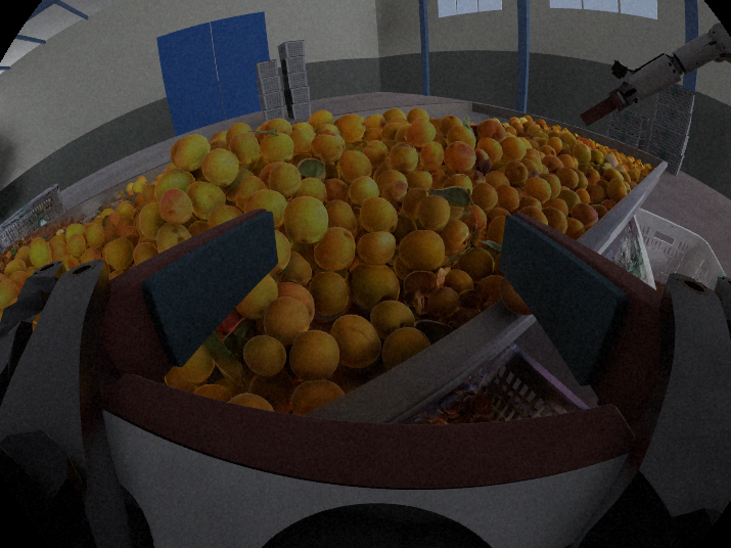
Prompt: Would you say the apricot at 347,330 is behind the spot at pixel 462,303, depth-wise, from the camera's view? Format: JSON
Response: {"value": false}

Prompt: Would you say the spot at pixel 576,235 is behind the spot at pixel 386,116, depth-wise, from the camera's view? Format: JSON
Response: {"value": false}

Prompt: Would you say the spot at pixel 223,306 is behind the spot at pixel 573,230, depth-wise, from the camera's view? Format: JSON
Response: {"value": false}

Prompt: Would you say the spot at pixel 551,308 is behind the spot at pixel 367,199, depth-wise, from the camera's view? Format: JSON
Response: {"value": false}

Prompt: what's the real distance the spot at pixel 576,235 to the apricot at 347,330
I need it in inches. Round it. Format: JSON
Response: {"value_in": 11}

